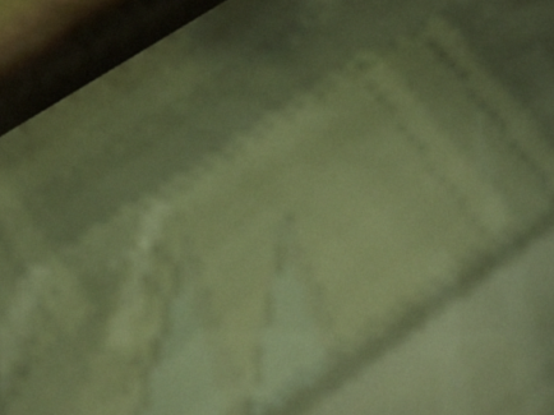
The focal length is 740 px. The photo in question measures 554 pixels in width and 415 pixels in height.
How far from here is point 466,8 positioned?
0.244 metres

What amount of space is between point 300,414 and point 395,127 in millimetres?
92

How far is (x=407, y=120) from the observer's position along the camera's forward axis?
0.720 feet

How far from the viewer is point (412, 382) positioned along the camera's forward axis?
16.7 cm

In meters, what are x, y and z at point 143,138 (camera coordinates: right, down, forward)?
(-0.045, -0.023, 0.251)

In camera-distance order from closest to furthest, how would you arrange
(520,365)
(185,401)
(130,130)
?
(520,365)
(185,401)
(130,130)

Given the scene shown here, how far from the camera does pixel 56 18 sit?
287mm

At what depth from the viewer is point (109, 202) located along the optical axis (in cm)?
23.6

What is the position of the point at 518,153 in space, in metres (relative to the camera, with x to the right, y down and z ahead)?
(0.066, -0.015, 0.199)

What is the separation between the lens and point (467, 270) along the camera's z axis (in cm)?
18.1

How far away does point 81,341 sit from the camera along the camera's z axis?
20.4cm

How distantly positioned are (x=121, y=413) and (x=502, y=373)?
94mm

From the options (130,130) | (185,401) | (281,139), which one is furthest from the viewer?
(130,130)

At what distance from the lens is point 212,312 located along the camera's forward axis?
7.75 inches

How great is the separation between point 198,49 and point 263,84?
0.038 m

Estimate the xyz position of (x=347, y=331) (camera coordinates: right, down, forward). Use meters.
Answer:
(0.018, 0.031, 0.181)

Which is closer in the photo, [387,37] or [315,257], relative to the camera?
[315,257]

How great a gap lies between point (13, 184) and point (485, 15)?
16.9 centimetres

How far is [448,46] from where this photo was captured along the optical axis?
235 mm

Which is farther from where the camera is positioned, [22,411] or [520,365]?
[22,411]

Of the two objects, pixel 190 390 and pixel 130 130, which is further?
pixel 130 130

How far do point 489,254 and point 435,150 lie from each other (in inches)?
1.56

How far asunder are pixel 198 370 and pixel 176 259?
0.038 metres
